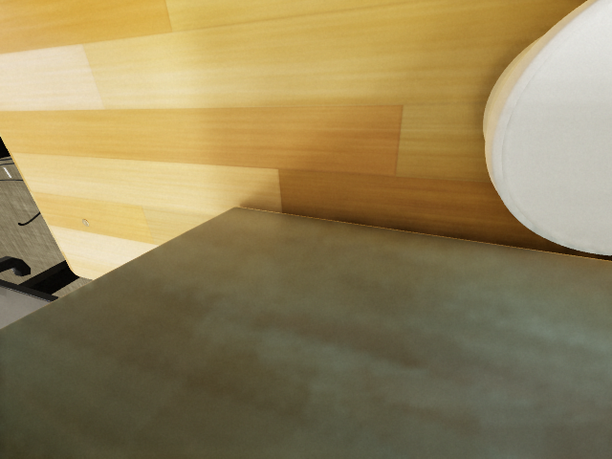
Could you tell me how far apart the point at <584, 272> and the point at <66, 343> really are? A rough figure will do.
around 16 cm
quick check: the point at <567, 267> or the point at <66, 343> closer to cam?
the point at <66, 343>
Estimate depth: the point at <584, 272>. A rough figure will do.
around 10 cm
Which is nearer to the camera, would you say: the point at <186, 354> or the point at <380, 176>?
the point at <186, 354>
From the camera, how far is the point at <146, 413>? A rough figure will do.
around 5 cm
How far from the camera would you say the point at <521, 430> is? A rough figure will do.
around 5 cm
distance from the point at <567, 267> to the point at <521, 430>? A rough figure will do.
around 8 cm
